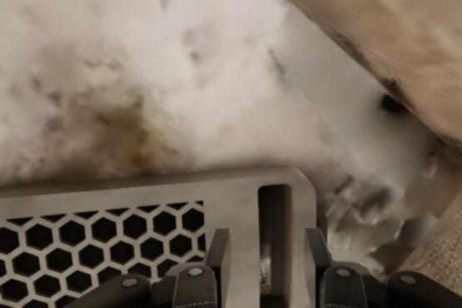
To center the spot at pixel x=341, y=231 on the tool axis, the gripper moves 2.0 in to the right and 0.8 in down.
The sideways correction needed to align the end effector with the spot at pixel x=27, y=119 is 4.8 in to the left.
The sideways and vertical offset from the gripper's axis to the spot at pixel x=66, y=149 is 4.2 in to the left and 1.6 in up.
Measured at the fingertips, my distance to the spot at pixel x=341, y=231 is 3.6 in.
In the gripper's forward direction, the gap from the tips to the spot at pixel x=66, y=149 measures 1.2 in.
